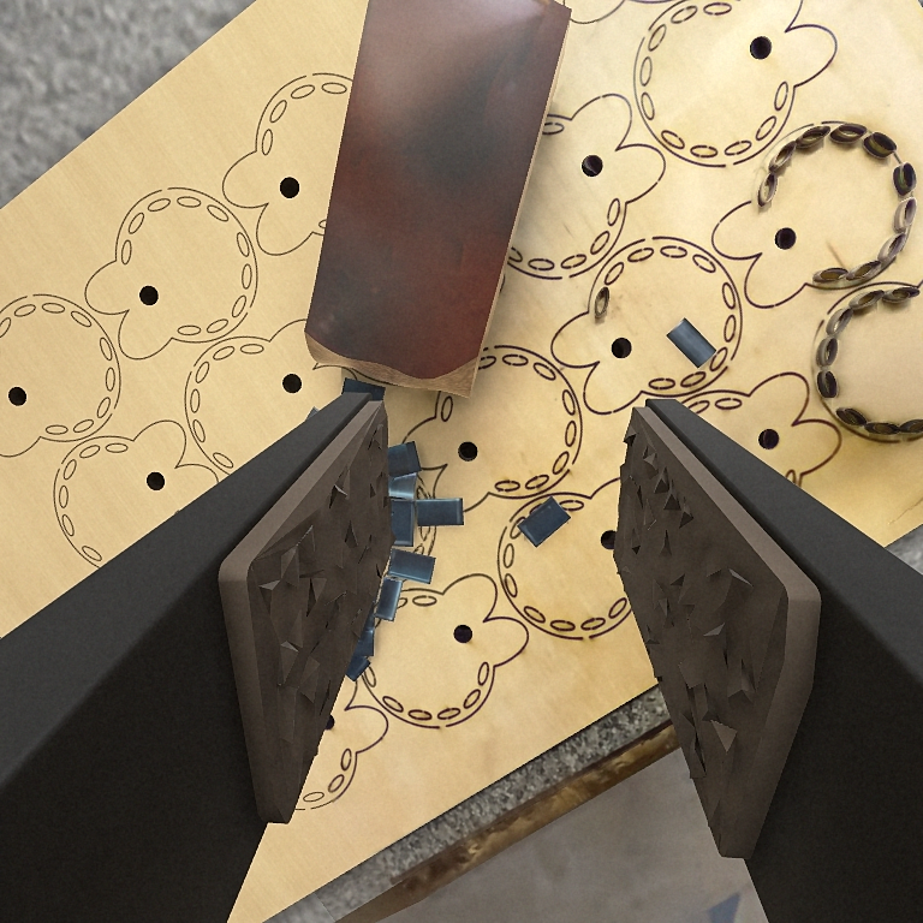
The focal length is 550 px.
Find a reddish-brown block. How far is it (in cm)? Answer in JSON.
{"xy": [416, 238], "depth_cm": 21.7}
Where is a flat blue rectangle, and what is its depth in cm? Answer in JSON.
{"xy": [545, 523], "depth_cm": 29.5}
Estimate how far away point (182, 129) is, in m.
0.286
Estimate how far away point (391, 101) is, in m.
0.211
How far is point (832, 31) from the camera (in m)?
0.264
